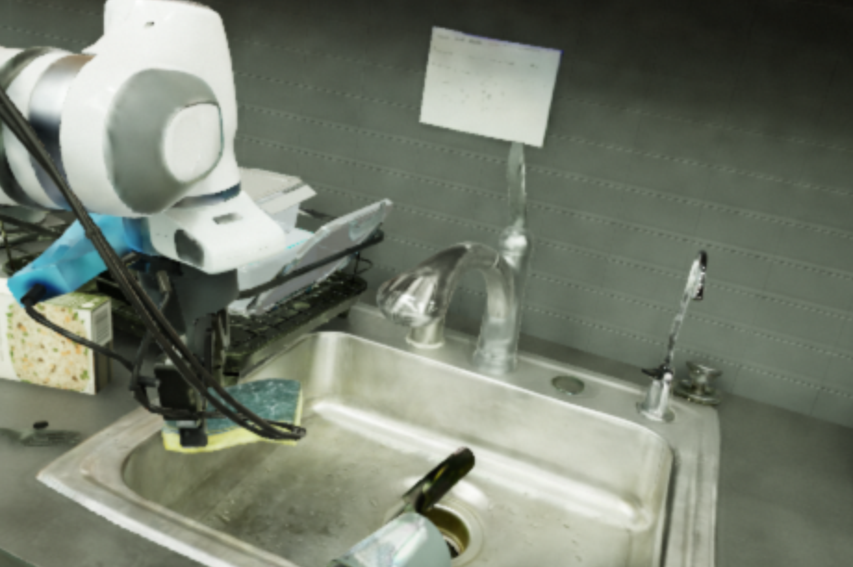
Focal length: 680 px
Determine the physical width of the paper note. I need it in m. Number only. 0.123
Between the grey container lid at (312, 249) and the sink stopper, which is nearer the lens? grey container lid
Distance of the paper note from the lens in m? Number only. 0.906
